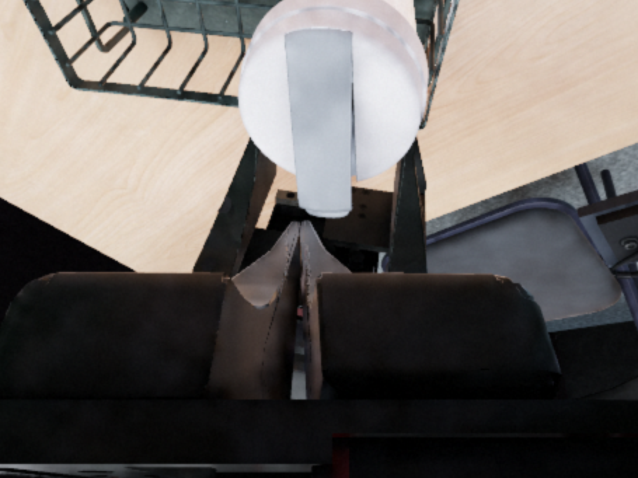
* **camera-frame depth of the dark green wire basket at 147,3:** 294 millimeters
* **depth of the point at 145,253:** 633 millimeters
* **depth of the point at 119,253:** 648 millimeters
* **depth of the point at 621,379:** 1249 millimeters
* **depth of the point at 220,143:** 419 millimeters
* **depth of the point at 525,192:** 1191 millimeters
